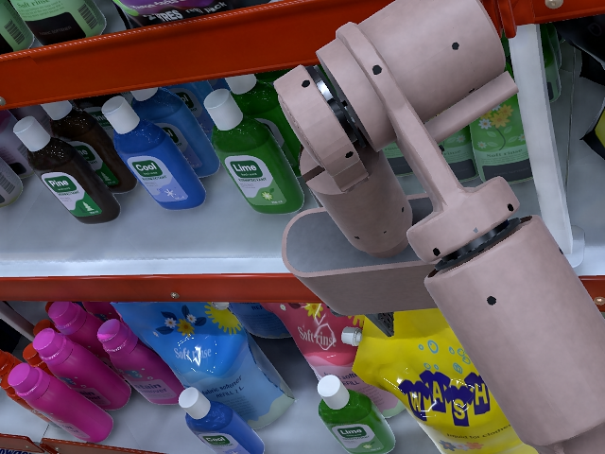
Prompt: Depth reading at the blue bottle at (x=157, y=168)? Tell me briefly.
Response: Depth: 86.3 cm.

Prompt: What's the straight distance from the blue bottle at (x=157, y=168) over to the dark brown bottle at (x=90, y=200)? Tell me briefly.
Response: 13.0 cm

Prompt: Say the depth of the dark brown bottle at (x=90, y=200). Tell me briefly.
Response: Depth: 93.5 cm.

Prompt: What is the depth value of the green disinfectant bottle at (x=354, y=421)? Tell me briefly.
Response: I'd estimate 88.3 cm.

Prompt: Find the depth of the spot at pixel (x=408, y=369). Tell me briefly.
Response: 83.5 cm or so.

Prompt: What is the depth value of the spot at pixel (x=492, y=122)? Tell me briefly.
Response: Roughly 68.6 cm from the viewpoint.

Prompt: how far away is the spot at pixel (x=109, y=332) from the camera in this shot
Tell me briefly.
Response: Roughly 104.1 cm.

